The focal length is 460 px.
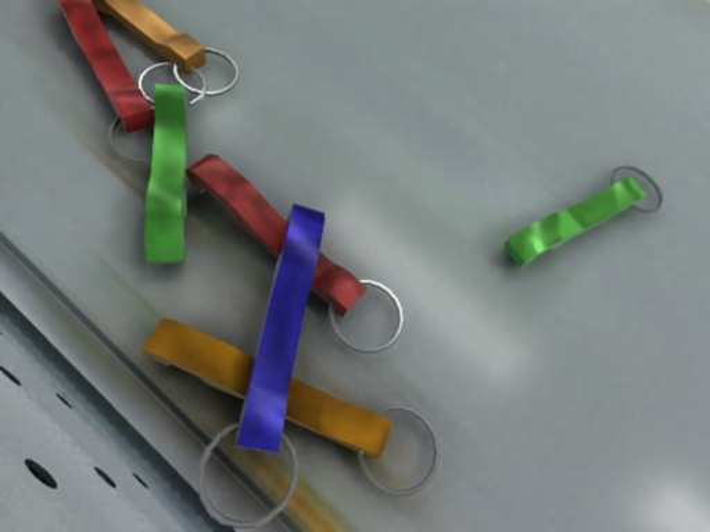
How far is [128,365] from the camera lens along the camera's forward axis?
0.113m

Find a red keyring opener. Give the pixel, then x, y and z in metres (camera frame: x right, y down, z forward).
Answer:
(96,38), at (-0.083, -0.073, 0.147)

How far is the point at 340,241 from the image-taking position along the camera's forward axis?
139 millimetres

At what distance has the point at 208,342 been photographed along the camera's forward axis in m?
0.108

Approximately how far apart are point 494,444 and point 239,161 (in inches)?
4.38

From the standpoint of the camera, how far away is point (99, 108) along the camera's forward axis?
0.144 m

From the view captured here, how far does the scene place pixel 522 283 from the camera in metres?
0.145

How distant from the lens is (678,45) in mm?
224

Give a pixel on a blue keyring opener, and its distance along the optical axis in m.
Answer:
[278, 352], 0.107 m

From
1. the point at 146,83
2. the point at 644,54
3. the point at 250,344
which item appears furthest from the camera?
the point at 644,54

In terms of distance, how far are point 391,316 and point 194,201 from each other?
0.220 feet

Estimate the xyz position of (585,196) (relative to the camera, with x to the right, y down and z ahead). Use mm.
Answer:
(84, -26, 167)

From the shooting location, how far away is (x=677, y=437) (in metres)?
0.132

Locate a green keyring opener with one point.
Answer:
(171,148)

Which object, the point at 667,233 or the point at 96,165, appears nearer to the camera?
the point at 96,165

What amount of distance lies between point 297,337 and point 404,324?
0.035 metres

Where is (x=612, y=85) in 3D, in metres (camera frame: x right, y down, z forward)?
(0.112, -0.079, 0.199)

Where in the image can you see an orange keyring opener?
(171,45)

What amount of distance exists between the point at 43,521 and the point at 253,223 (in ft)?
0.298

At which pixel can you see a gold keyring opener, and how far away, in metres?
[366, 438], 0.109 metres

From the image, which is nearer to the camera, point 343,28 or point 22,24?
point 22,24

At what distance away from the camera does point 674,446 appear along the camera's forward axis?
0.131 meters
